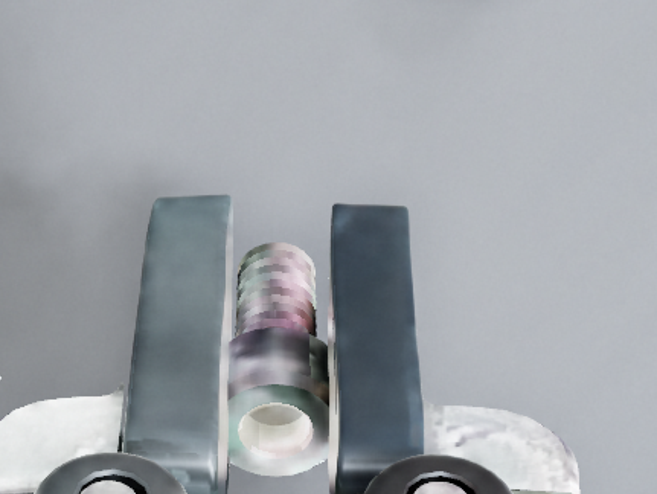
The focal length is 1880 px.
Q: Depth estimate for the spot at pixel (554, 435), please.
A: About 15.0 cm
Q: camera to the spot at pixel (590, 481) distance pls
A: About 22.6 cm
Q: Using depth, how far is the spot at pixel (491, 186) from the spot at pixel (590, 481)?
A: About 3.7 cm
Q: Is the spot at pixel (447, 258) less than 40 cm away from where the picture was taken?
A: Yep
